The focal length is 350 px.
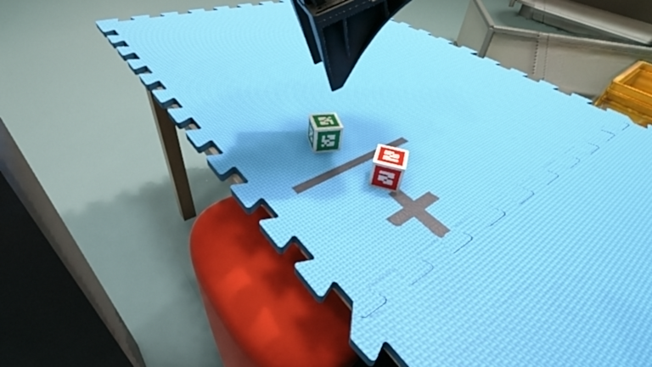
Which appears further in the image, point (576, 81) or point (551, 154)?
point (576, 81)

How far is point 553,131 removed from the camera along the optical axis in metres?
0.491

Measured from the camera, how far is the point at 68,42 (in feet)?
5.535

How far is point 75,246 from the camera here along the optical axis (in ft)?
1.550

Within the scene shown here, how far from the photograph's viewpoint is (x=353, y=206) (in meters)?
0.346

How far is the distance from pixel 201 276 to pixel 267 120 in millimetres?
204

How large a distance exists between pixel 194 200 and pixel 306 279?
81.3 cm

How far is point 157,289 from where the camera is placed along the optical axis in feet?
2.615

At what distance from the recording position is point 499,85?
594 mm

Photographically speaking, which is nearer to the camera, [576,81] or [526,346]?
[526,346]

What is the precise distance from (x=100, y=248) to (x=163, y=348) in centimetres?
32.5

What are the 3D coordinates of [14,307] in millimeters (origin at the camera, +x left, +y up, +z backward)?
(297, -119, -336)

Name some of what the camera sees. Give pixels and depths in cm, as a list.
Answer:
- red cube [394,170]: 35.0 cm
- green cube [323,130]: 38.9 cm

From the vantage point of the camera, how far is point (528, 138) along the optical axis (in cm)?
47.2

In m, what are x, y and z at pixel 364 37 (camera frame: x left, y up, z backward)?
(-0.035, 0.132, -0.319)

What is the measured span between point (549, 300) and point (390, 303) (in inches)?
5.18

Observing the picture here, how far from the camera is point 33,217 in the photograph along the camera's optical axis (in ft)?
0.999

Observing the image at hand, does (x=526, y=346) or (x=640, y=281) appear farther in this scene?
(x=640, y=281)
